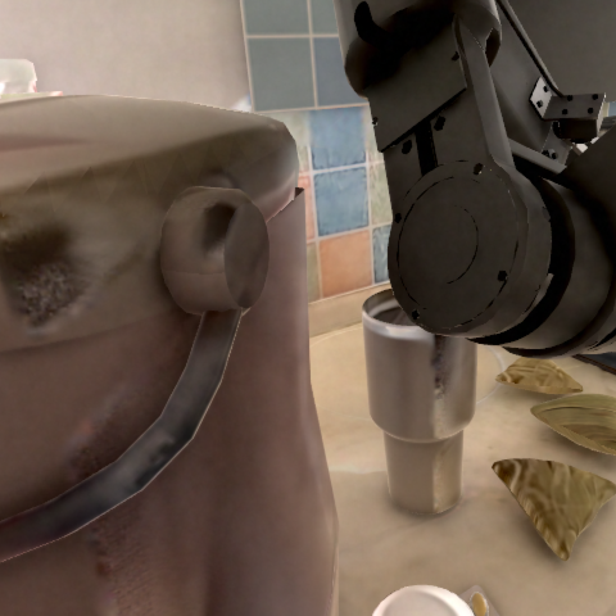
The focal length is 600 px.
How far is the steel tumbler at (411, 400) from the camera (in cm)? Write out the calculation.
Physical size ~ 9.2 cm
Endpoints: (368, 404), (475, 396)
Apparent size = sqrt((475 - 368)**2 + (404 - 396)**2) = 107 px
Depth = focal length * physical size / apparent size = 600 * 9.2 / 107 = 51.6 cm
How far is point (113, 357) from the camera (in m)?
0.193
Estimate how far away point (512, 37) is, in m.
0.395
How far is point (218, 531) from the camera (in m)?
0.244
